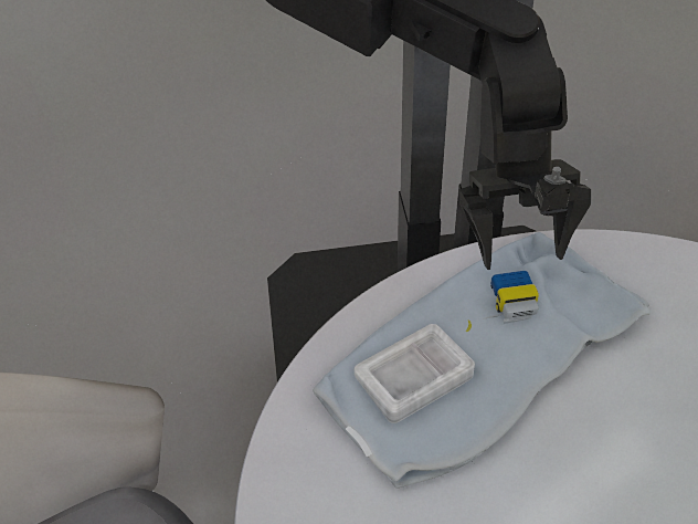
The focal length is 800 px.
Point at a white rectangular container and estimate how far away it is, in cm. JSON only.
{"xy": [391, 369], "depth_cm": 87.9}
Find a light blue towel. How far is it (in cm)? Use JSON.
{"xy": [440, 431], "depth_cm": 84.1}
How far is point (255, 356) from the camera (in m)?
1.831
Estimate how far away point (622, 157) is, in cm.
218.3
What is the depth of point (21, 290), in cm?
201.3
